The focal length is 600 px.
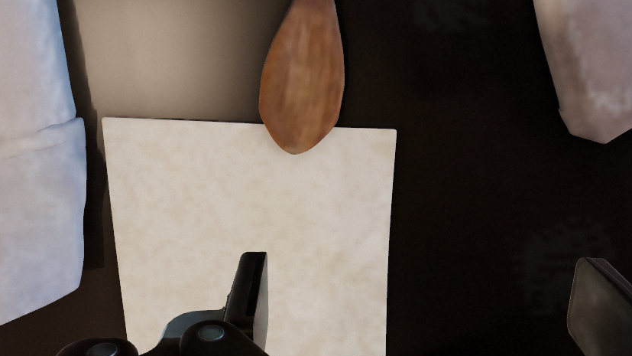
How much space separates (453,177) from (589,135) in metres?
0.077

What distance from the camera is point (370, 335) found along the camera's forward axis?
0.390 meters

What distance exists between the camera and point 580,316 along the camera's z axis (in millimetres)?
154

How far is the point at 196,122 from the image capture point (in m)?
0.344

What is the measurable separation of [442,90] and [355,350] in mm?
176

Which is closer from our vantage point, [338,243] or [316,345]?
[338,243]

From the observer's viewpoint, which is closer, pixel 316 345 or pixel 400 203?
pixel 400 203

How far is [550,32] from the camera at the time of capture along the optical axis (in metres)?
0.311

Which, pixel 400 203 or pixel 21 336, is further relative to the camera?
pixel 21 336

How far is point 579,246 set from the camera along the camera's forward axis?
1.220ft

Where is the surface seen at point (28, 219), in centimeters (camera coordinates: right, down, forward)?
(-16.0, 2.3, 33.6)

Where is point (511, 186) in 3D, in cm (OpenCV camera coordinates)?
(11.7, 0.5, 35.9)

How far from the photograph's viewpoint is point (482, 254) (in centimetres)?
37.4

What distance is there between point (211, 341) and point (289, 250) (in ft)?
0.856

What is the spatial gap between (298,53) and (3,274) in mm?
202

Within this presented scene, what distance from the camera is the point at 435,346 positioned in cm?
39.6

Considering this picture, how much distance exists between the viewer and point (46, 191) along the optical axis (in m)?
0.329
